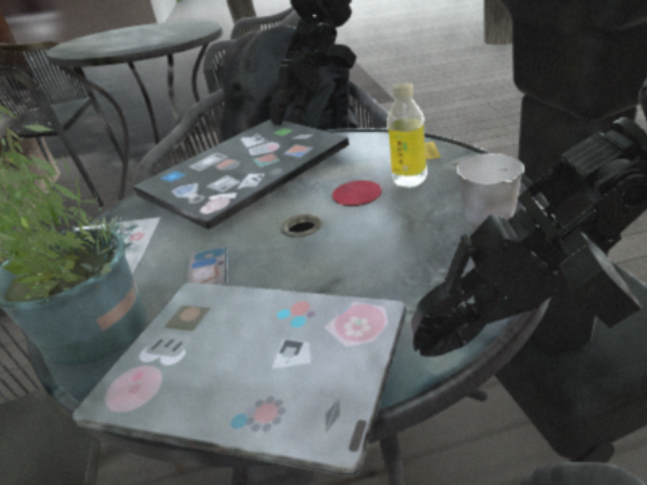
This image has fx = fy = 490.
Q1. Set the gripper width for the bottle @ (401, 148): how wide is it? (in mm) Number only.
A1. 58

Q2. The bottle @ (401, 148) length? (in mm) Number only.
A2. 149

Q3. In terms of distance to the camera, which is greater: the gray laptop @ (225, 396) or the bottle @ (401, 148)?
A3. bottle

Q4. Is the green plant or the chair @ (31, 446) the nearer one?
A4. green plant

